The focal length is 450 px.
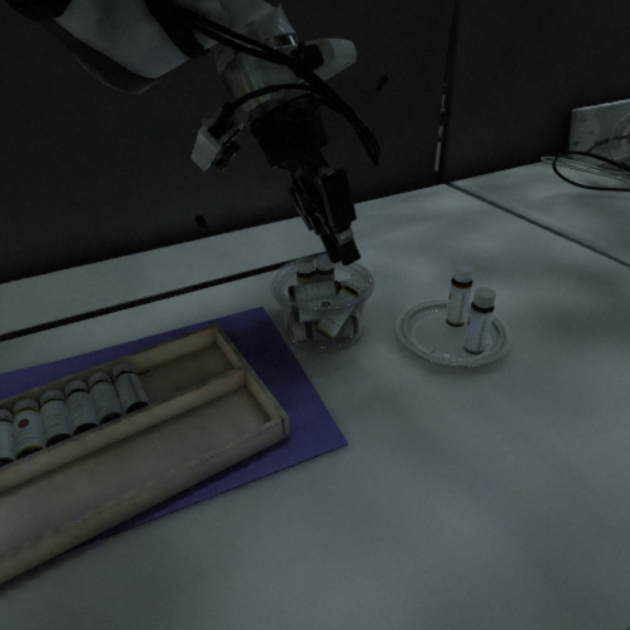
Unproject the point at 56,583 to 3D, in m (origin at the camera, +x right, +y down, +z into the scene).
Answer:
(-0.191, 0.198, 0.331)

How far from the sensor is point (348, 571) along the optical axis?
32.9 cm

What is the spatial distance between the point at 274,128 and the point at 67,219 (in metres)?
0.456

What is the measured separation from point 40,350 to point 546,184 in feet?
3.196

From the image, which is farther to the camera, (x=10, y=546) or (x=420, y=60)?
(x=420, y=60)

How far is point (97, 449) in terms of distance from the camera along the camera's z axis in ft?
1.396

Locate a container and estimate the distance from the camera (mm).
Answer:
(341, 327), 510 mm

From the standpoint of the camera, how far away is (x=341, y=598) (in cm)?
31.5

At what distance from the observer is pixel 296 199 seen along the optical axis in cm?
53.8

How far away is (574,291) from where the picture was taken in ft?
2.025

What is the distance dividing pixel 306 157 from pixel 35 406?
37.1 cm

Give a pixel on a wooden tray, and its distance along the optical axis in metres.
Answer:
(196, 370), 0.513 metres

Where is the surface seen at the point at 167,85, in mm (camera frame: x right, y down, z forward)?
(-227, -351, 687)

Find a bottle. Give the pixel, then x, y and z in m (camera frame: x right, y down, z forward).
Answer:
[125,378], at (-0.198, 0.067, 0.468)

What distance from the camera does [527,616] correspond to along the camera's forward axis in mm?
301

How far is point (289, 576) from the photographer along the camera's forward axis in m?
0.328

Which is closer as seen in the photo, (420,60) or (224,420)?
(224,420)

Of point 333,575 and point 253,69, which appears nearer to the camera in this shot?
point 333,575

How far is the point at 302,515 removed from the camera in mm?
366

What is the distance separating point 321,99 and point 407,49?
54.4 cm
